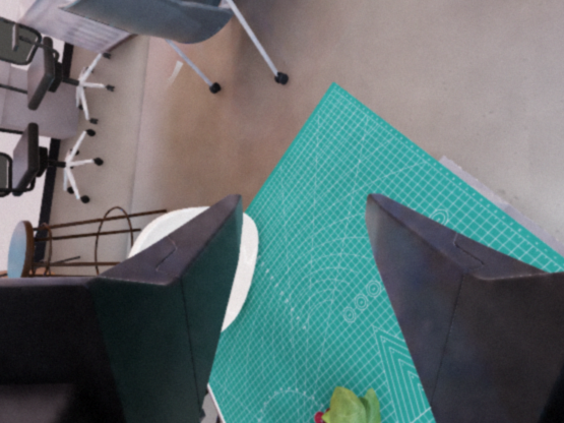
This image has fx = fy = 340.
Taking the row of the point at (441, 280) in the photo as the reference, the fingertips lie above it.
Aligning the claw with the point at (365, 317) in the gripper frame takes 107 mm right and 326 mm down.
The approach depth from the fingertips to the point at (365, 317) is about 257 mm.
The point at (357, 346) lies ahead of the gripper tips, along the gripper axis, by 244 mm.
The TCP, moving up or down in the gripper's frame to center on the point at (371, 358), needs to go 367 mm down.
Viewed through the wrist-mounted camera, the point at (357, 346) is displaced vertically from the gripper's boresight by 365 mm down.
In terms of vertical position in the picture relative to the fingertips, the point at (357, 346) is further down.
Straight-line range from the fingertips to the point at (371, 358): 446 mm.
